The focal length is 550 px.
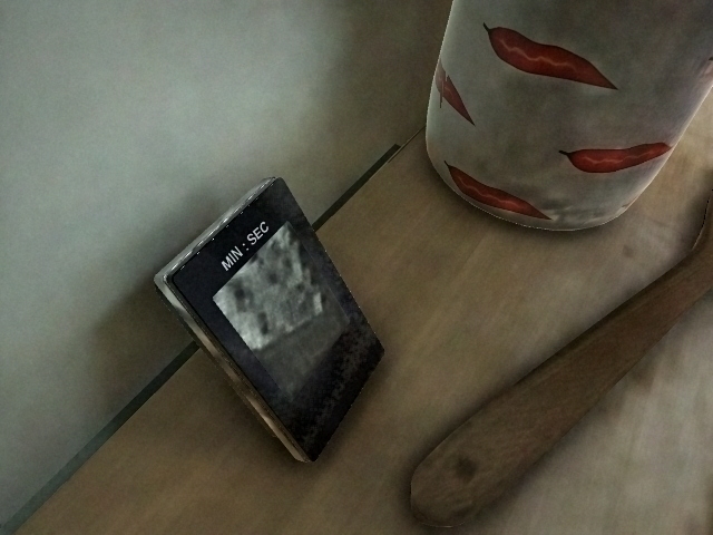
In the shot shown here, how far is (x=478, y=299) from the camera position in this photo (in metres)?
0.271

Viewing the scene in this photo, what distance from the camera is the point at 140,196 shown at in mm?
173

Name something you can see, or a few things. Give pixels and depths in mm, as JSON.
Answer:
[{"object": "small black timer", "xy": [289, 365], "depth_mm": 194}, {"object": "wooden utensil", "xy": [453, 497], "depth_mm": 199}]

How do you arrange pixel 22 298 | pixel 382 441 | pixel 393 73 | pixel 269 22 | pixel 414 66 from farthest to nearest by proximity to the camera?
pixel 414 66
pixel 393 73
pixel 382 441
pixel 269 22
pixel 22 298

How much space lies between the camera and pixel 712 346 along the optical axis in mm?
266

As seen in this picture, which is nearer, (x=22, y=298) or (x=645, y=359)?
(x=22, y=298)

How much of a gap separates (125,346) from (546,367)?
0.171 meters

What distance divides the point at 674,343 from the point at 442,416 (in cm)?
12.4

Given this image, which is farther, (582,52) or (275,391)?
(582,52)

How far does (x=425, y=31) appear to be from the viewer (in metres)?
0.306

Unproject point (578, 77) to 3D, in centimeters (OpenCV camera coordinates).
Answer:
(9.5, -8.1, 23.5)

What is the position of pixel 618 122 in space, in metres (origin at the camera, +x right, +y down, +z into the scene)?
(0.117, -0.065, 0.247)

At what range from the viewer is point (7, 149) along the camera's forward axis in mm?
127

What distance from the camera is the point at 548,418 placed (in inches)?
8.73

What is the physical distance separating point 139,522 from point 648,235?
28.9 centimetres

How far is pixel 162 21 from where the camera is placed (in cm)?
14.8

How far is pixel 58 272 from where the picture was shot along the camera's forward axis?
0.158 m

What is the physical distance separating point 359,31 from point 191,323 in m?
0.149
